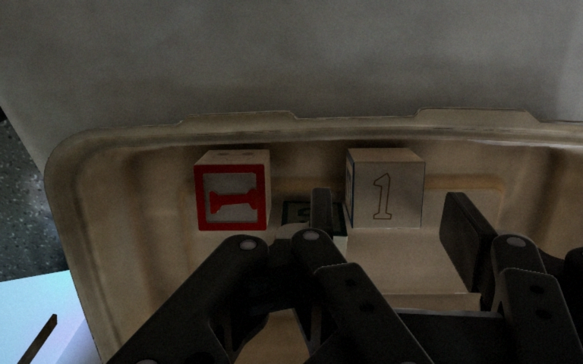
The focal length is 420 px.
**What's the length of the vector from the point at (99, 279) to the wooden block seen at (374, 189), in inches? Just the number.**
5.2

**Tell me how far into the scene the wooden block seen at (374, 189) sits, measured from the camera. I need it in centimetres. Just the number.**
17.7

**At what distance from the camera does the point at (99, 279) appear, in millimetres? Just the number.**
196

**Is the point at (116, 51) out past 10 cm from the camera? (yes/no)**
Yes.

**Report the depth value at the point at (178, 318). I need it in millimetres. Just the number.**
91

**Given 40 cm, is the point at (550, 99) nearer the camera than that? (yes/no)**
Yes.

